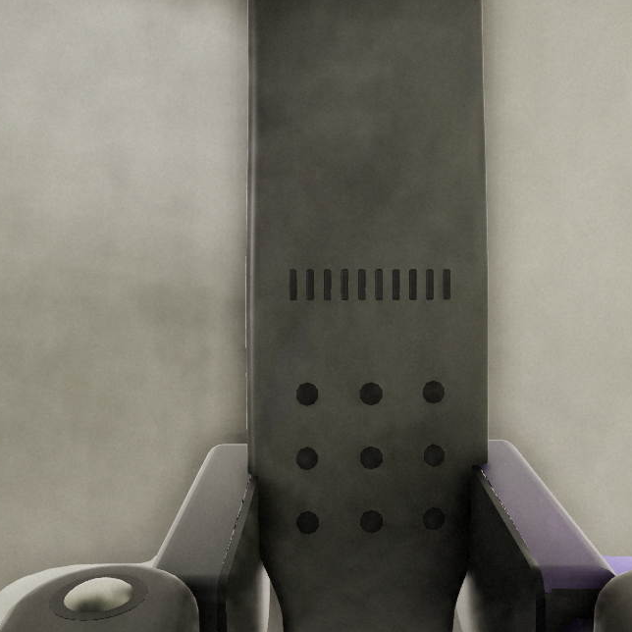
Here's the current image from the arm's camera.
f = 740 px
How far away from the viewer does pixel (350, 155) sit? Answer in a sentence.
It's 0.076 m away.
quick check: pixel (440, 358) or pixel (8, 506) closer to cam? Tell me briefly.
pixel (440, 358)
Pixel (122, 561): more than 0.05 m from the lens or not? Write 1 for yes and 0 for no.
1
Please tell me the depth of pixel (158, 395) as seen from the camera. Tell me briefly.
Looks like 0.104 m.
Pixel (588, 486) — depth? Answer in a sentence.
The depth is 0.111 m.
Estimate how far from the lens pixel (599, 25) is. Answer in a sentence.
The depth is 0.103 m.
